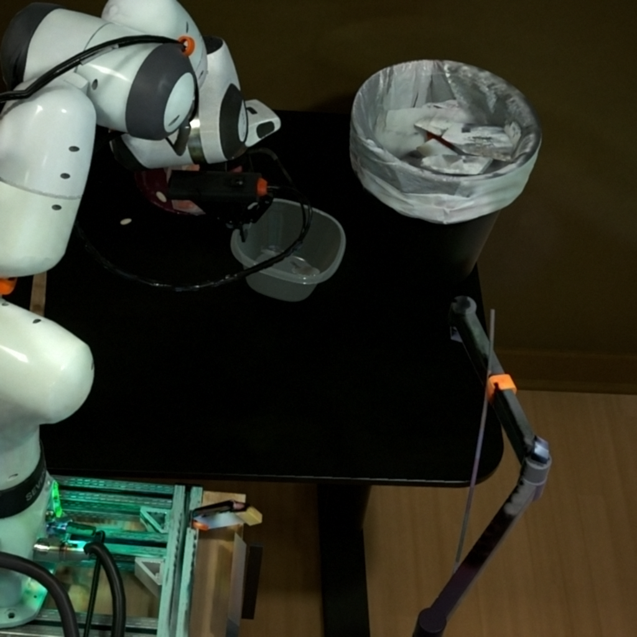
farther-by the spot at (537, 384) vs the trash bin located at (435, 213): 3.3 ft
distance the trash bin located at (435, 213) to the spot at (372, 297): 0.7 ft
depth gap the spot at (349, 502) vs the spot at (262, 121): 2.1 ft
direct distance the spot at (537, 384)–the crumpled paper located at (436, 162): 3.6 ft
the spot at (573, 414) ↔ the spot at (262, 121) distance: 4.2 ft
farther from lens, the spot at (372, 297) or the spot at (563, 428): the spot at (563, 428)
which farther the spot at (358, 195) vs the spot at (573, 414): the spot at (573, 414)
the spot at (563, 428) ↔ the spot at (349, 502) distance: 1.9 ft
